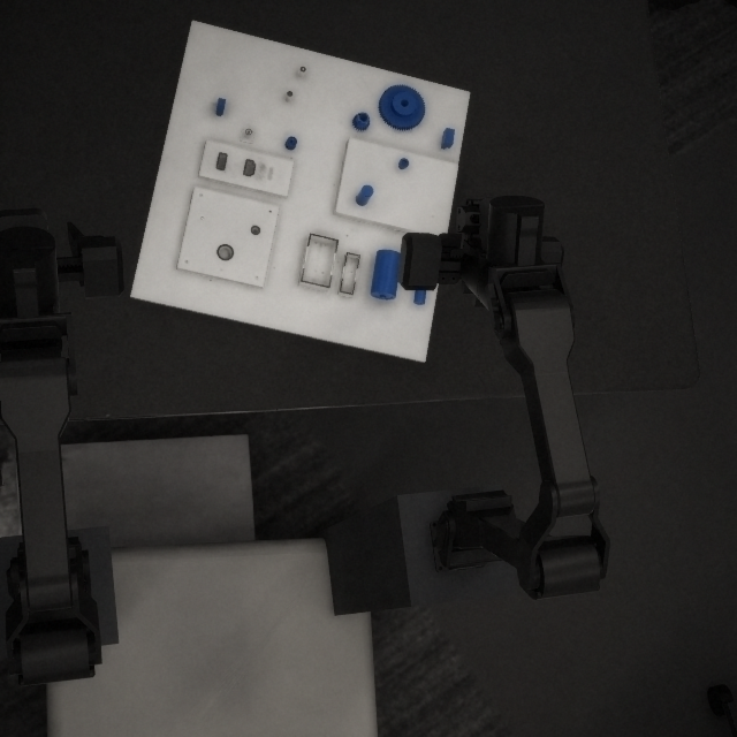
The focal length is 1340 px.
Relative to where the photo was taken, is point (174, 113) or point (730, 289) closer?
point (174, 113)

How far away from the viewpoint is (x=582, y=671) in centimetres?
247.0

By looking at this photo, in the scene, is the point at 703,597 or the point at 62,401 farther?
the point at 703,597

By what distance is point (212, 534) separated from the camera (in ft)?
7.624

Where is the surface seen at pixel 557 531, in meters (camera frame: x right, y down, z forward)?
(0.355, 0.305, 2.514)

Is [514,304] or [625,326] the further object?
[625,326]

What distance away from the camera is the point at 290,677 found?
2.136 m

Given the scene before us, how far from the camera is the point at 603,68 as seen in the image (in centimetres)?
188.1

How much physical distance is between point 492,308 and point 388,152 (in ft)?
1.574

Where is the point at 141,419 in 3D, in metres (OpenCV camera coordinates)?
(-0.405, 0.091, 2.392)

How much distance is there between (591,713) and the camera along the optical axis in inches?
96.78

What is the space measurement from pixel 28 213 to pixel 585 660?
1568 mm

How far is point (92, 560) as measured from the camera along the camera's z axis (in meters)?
1.604

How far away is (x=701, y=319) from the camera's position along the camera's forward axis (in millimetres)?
2665

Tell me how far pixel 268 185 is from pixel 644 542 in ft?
3.902

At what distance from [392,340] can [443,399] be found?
101mm

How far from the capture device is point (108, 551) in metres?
1.610
